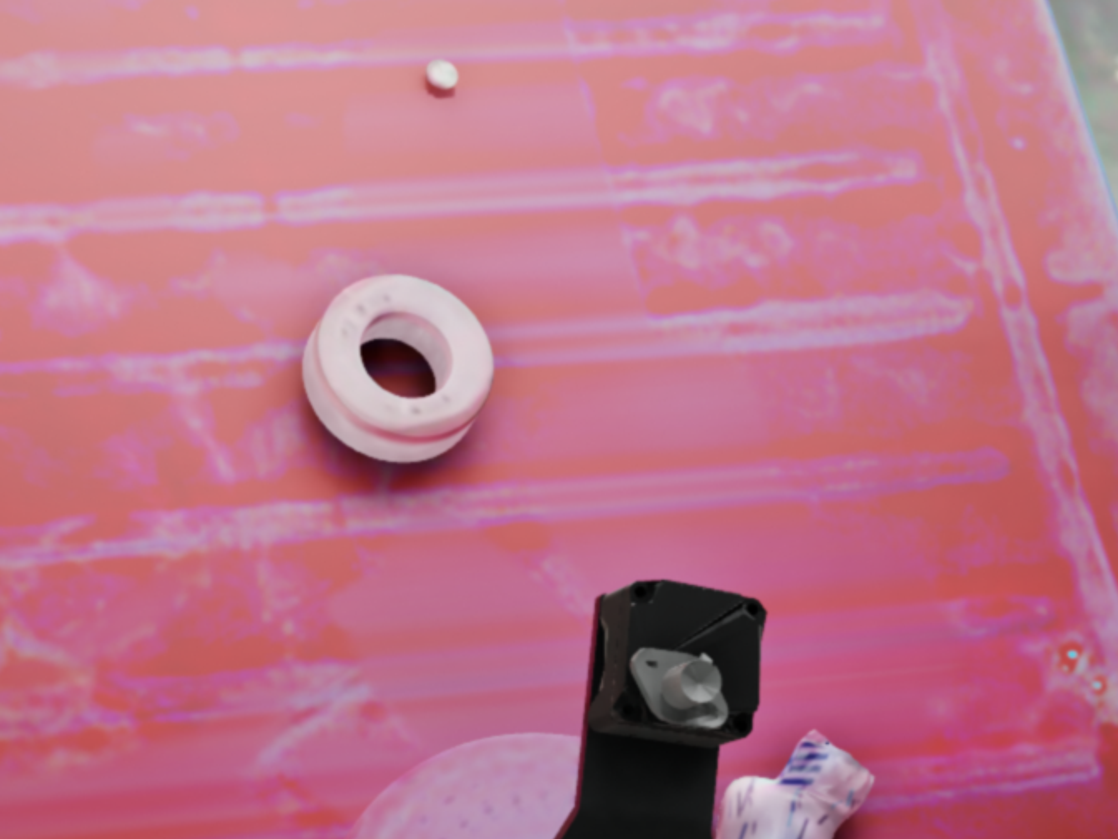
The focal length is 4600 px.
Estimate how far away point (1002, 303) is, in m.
1.129
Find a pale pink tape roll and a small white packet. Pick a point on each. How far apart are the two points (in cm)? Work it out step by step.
Pale pink tape roll: pixel (339, 364), depth: about 104.7 cm
Small white packet: pixel (769, 809), depth: about 102.1 cm
Gap across the image: about 13.7 cm
Depth gap = 104.7 - 102.1 = 2.6 cm
Straight-line distance = sqrt(gap across the image^2 + depth gap^2) = sqrt(13.7^2 + 2.6^2) = 13.9 cm
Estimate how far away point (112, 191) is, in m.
1.068
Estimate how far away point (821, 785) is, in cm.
103.1
